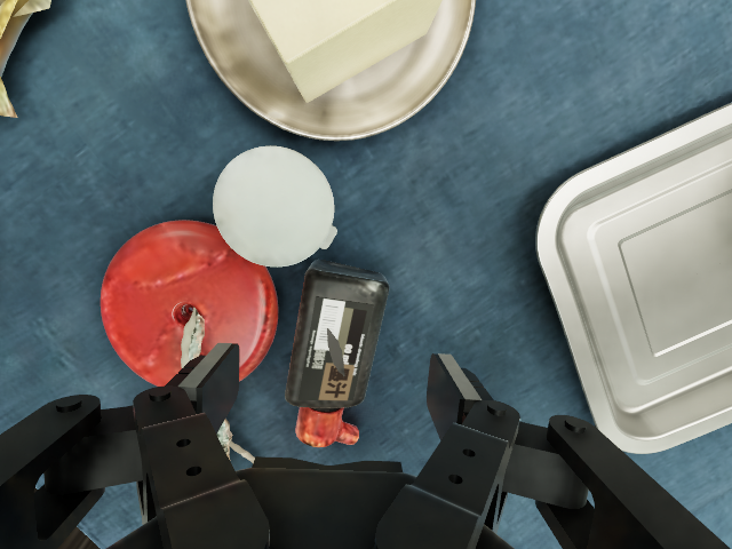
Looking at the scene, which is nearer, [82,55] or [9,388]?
[82,55]

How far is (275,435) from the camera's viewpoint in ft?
0.809

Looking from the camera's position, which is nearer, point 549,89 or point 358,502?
point 358,502

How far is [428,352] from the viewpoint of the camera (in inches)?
9.48

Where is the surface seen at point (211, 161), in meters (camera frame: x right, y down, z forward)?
(-0.084, -0.061, 0.209)

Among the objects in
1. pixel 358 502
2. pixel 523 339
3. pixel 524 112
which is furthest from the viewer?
pixel 523 339

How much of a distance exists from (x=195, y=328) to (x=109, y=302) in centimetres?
5.0

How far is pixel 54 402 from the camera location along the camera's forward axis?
0.093 meters

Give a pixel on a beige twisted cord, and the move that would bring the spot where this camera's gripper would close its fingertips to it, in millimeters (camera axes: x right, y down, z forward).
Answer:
[187,341], offset (-81, -2, 52)

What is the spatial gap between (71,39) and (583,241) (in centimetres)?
29.5

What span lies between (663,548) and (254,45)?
0.235 m

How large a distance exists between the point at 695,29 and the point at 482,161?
13.3 centimetres

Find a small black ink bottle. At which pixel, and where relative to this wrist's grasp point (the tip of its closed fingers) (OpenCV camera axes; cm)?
[348,321], offset (0.3, -1.3, 5.1)

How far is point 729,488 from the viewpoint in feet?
0.910

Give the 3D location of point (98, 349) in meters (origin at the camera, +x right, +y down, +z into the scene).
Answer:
(-0.157, 0.044, 0.228)

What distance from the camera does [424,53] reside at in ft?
0.661

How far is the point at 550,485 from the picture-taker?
97mm

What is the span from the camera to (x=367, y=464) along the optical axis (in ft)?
0.269

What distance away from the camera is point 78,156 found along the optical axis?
20.5 cm
